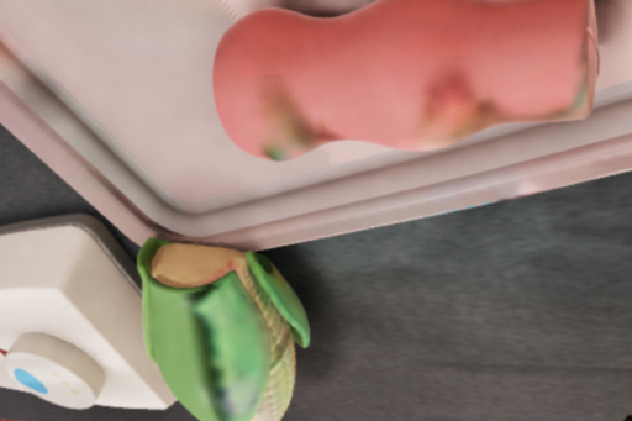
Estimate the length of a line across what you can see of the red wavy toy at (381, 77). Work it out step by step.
True size ≈ 6.8 cm
Edge pixels: (212, 88), (599, 63)
Size in the image = √((599 − 212)² + (88 − 63)²) = 388 px
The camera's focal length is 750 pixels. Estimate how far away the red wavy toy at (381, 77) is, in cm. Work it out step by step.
Depth = focal length × true size / size in the image = 750 × 6.8 / 388 = 13.1 cm
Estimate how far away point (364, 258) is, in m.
0.21
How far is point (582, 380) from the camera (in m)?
0.23
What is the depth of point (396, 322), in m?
0.23
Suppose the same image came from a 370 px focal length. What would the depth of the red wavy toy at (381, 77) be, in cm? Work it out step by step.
Depth = focal length × true size / size in the image = 370 × 6.8 / 388 = 6.5 cm
